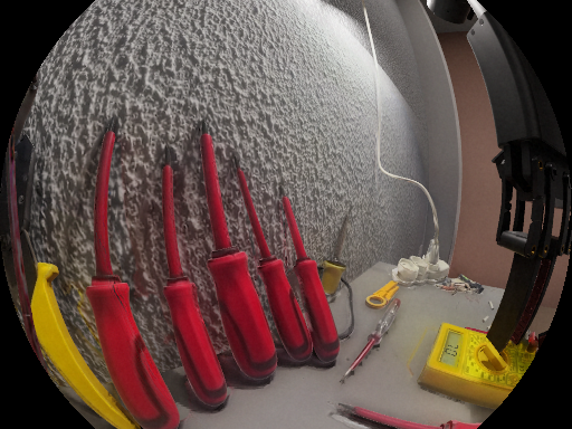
What is the distance between the camera and the yellow soldering iron at (335, 268)?
A. 11.7 cm
B. 24.3 cm
C. 5.6 cm
B
Find the distance between pixel (342, 15) and the camera.
A. 12.0 cm
B. 52.0 cm
C. 108.4 cm
D. 25.0 cm
D
Tell me how far into the scene pixel (320, 317) sits, measured from the camera.
A. 8.4 cm
B. 5.1 cm
C. 13.9 cm
C
